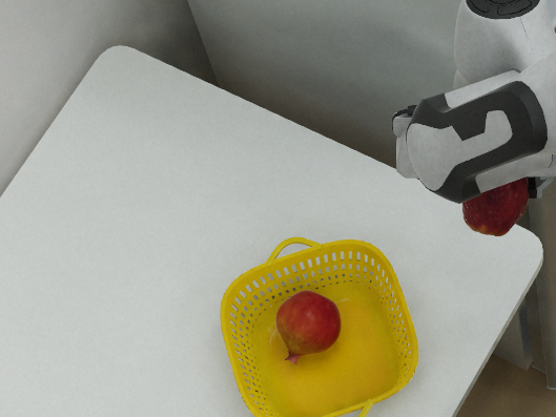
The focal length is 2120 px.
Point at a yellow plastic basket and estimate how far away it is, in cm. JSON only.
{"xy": [372, 354], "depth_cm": 234.0}
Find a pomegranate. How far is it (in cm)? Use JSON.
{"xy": [309, 329], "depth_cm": 229.0}
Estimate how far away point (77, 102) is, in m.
2.549
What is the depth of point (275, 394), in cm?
232.7
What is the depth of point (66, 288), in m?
2.431
